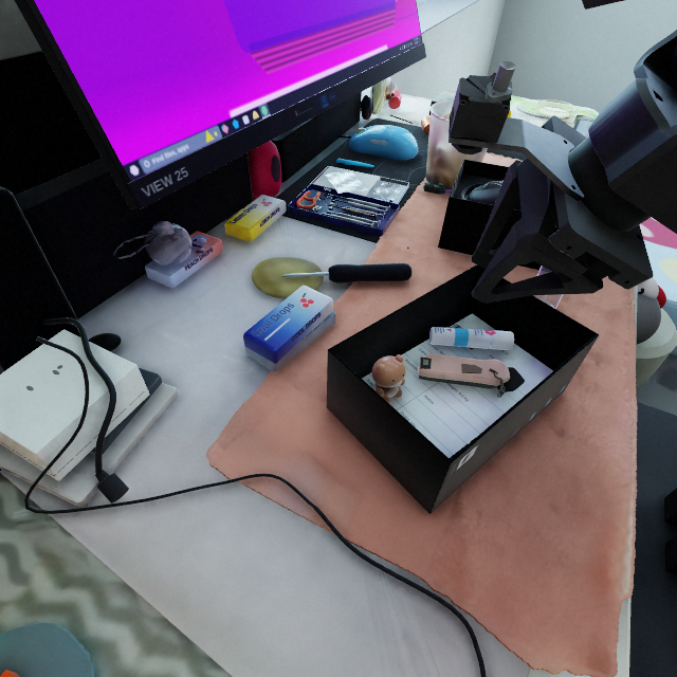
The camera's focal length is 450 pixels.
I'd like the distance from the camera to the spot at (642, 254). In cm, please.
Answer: 25.1 cm
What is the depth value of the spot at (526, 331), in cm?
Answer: 39.3 cm
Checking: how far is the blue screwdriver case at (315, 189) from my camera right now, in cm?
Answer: 63.7 cm
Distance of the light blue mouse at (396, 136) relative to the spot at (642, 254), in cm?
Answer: 53.4 cm
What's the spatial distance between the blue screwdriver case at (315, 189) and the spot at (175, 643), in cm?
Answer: 54.7 cm
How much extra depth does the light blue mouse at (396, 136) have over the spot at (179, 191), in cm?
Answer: 21.7 cm
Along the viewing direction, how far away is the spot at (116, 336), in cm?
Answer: 40.6 cm
